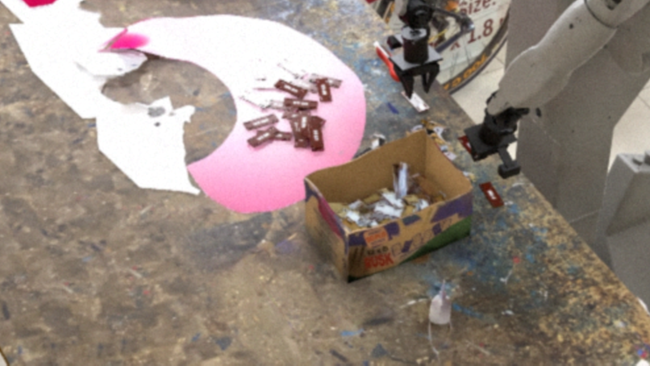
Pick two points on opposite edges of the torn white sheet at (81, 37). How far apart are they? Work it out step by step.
Real span: about 24.8 cm
Endpoints: (22, 50), (123, 29)
Apparent span = sqrt((123 - 22)^2 + (50 - 29)^2) = 103 px
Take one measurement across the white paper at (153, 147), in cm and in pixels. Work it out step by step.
Real span: about 18.5 cm
Endpoints: (101, 151), (184, 145)
Apparent span = sqrt((184 - 101)^2 + (151 - 145)^2) = 83 px
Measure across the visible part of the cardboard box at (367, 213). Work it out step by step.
Real span: about 35.4 cm
Endpoints: (311, 236), (465, 175)
Apparent span = sqrt((465 - 311)^2 + (236 - 175)^2) = 166 px
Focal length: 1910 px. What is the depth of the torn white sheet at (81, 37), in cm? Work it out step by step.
Distance = focal length * real span / apparent span = 1910 * 24.8 / 103 = 459.9 cm
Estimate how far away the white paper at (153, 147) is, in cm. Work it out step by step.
Distance = focal length * real span / apparent span = 1910 * 18.5 / 83 = 425.7 cm
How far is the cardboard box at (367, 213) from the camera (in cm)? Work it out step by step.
Distance = focal length * real span / apparent span = 1910 * 35.4 / 166 = 407.3 cm
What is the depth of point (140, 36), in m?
4.63
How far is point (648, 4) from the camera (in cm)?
393.5
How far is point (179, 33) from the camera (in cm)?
464.8
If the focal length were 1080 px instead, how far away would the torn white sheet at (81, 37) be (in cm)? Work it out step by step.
Distance = focal length * real span / apparent span = 1080 * 24.8 / 103 = 260.0 cm
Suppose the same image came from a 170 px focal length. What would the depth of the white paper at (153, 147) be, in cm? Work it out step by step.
Distance = focal length * real span / apparent span = 170 * 18.5 / 83 = 37.9 cm
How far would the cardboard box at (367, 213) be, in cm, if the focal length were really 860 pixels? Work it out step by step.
Distance = focal length * real span / apparent span = 860 * 35.4 / 166 = 183.4 cm
